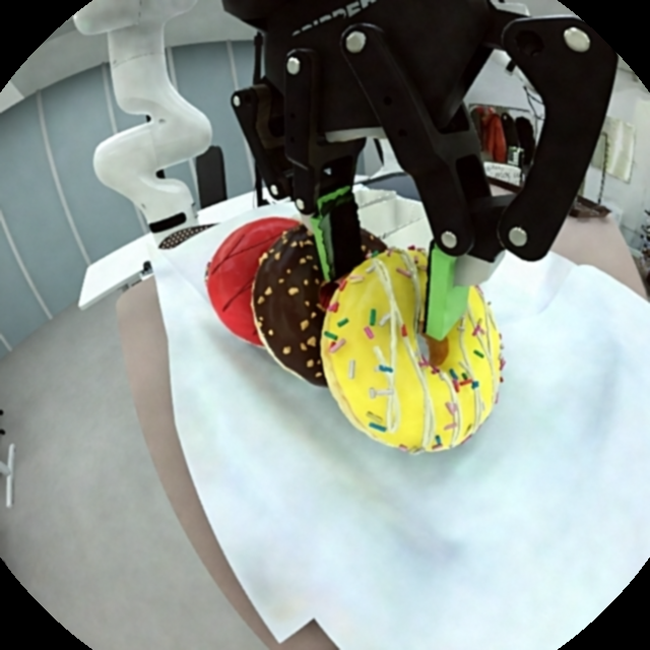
Q: I'd like the distance from the camera to the donut @ (x=469, y=362). I need it in cm. Tell me briefly.
A: 11.1 cm or so.
Q: How far is the surface at (x=514, y=269) from me, looking through this camera (cm)? Answer in a sentence.
A: I'd estimate 22.4 cm.
Q: How far does the surface at (x=521, y=241) lie from the point of view of this shot (cm)? Tell me briefly.
A: About 5.0 cm from the camera.
Q: If I'm looking through this camera, how far away is the surface at (x=340, y=177) (cm)? Tell me briefly.
A: Roughly 11.0 cm.
Q: what depth is the surface at (x=101, y=288) at
I need it in cm. Tell me briefly.
A: Approximately 77.0 cm.
Q: Is the surface at (x=181, y=500) less than 5 cm out from the lens?
A: Nope
Q: How much extra distance from the camera does the surface at (x=247, y=442) have compared with the surface at (x=497, y=561) (cm)? Tell me briefly.
A: 5.3 cm behind.
